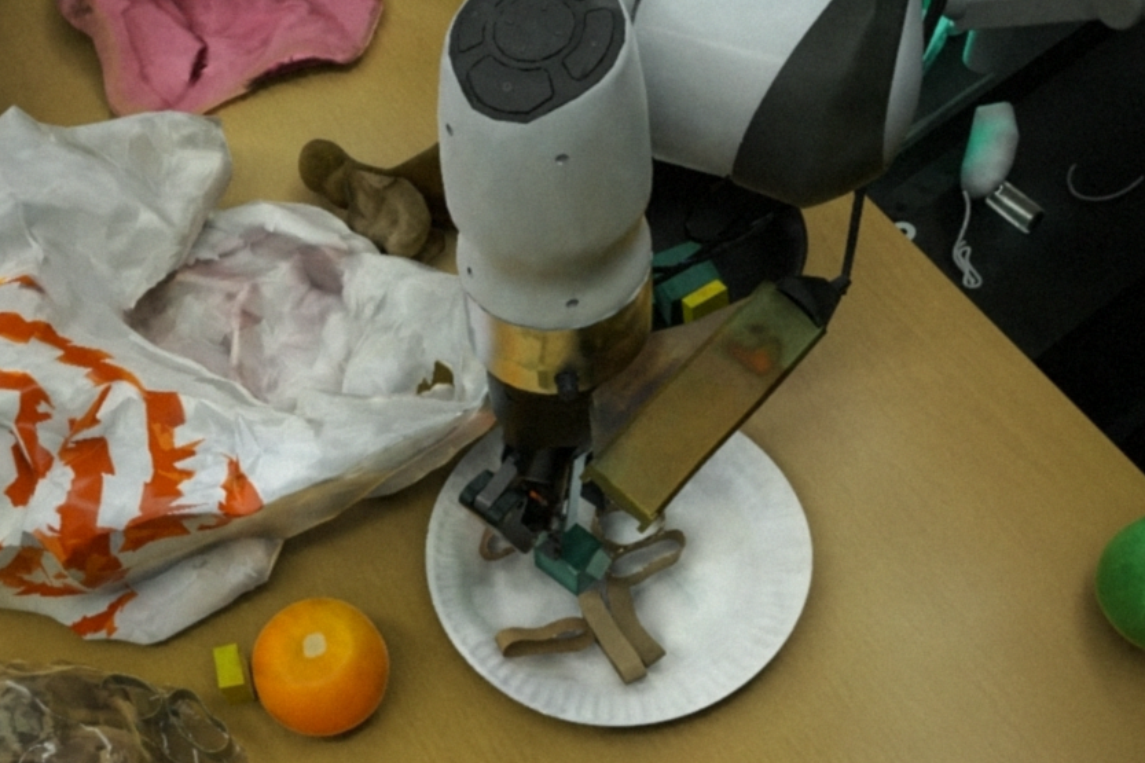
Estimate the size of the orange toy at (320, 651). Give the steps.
Actual span ≈ 7.6 cm
Edge pixels: (320, 598), (320, 735)
Span in pixels = 735 - 598 = 137 px
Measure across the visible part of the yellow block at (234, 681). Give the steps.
Actual span ≈ 3.5 cm
Edge pixels: (227, 644), (239, 703)
Span in pixels = sqrt((239 - 227)^2 + (703 - 644)^2) = 60 px
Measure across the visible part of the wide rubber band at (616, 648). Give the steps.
Actual span ≈ 6.0 cm
Edge pixels: (584, 592), (635, 681)
Span in pixels = sqrt((635 - 584)^2 + (681 - 592)^2) = 103 px
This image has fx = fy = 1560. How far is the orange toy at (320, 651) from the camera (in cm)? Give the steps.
Depth = focal length * actual span / span in pixels = 1560 * 7.6 / 137 = 86.5 cm
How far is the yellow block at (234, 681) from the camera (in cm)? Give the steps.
Depth = focal length * actual span / span in pixels = 1560 * 3.5 / 60 = 91.0 cm
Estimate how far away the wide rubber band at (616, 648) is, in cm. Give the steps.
Depth = focal length * actual span / span in pixels = 1560 * 6.0 / 103 = 90.9 cm
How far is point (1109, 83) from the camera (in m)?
1.254
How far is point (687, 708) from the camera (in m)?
0.859
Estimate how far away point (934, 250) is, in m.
1.180
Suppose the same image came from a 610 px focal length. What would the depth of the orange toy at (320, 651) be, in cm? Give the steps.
Depth = focal length * actual span / span in pixels = 610 * 7.6 / 137 = 33.8 cm
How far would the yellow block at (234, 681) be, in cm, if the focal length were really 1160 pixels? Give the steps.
Depth = focal length * actual span / span in pixels = 1160 * 3.5 / 60 = 67.7 cm
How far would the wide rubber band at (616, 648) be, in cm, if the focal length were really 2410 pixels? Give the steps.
Depth = focal length * actual span / span in pixels = 2410 * 6.0 / 103 = 140.4 cm
